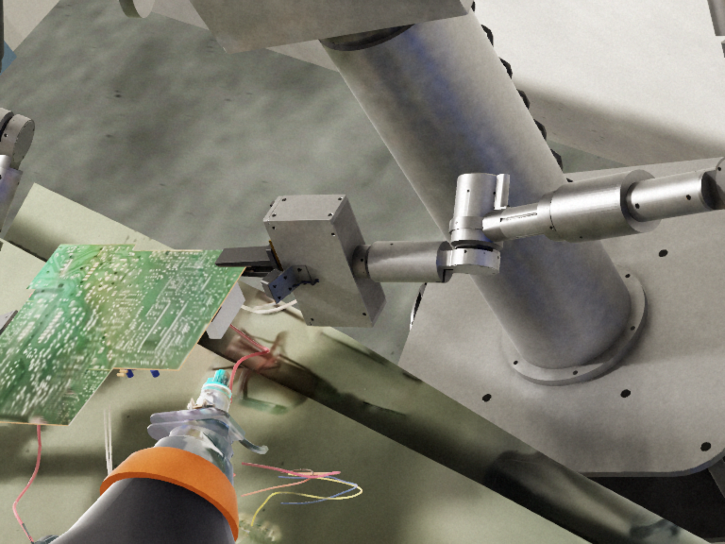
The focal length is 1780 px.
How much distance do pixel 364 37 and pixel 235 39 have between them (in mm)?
145

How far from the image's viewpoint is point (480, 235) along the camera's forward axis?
1807 millimetres

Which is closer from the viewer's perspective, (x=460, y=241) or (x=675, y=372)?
(x=460, y=241)

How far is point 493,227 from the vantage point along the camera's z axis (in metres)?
1.79

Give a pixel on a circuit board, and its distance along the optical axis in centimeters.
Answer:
[109, 287], 200.1 centimeters

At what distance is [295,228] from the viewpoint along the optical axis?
1.86 metres

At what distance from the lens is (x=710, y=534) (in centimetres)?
209.4

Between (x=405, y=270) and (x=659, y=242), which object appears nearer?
(x=405, y=270)

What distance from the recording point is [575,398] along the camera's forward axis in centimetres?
214.3

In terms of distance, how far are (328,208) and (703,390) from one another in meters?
0.52

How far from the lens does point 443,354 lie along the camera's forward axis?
229.8cm

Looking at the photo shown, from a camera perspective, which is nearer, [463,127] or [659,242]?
[463,127]

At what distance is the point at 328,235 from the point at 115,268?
0.999 ft

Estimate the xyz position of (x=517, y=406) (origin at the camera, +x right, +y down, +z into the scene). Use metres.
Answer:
(0.190, 0.165, 2.178)

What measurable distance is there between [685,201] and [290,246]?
1.558ft

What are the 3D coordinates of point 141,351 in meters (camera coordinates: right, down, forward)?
(-0.234, 0.084, 1.883)

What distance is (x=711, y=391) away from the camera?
2.05 m

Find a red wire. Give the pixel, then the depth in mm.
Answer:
[45, 541], 2075 mm

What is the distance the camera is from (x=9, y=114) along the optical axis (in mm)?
2213
